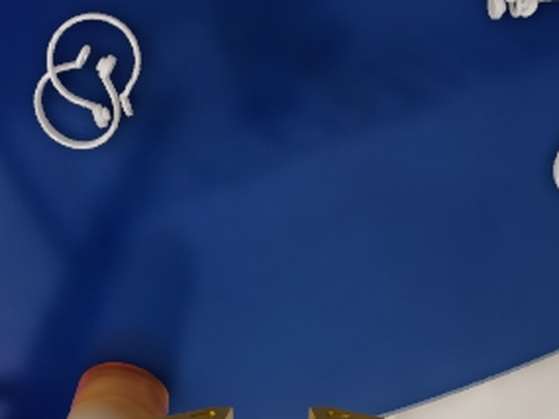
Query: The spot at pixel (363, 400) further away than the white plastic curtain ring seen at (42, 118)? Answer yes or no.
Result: Yes.
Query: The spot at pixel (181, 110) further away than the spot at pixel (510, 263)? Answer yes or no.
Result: No.
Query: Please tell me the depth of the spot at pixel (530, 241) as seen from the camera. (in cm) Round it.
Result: 35
